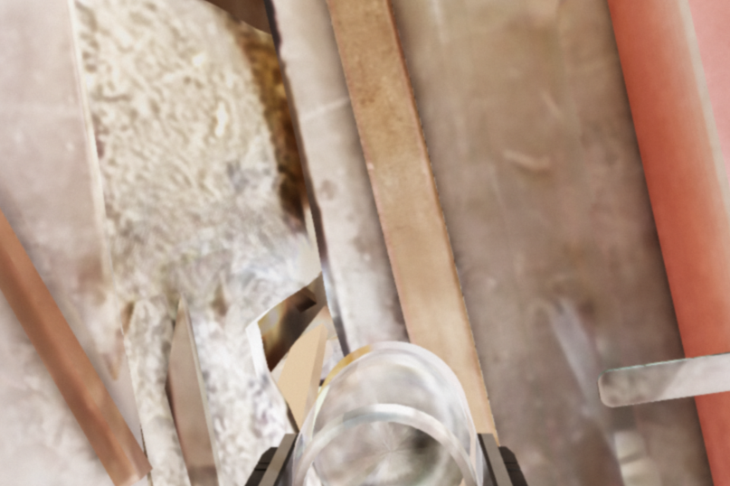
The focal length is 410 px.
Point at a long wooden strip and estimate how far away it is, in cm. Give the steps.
Position in the image: (371, 67)
Opposite edges: (350, 99), (411, 84)
Size in pixels = √((411 - 350)² + (99 - 84)²) = 63 px
Actual size ≈ 4.4 cm
Depth = focal length × actual size / size in pixels = 410 × 4.4 / 63 = 28.6 cm
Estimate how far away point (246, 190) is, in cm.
33.2
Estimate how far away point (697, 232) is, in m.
0.253
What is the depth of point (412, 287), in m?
0.296
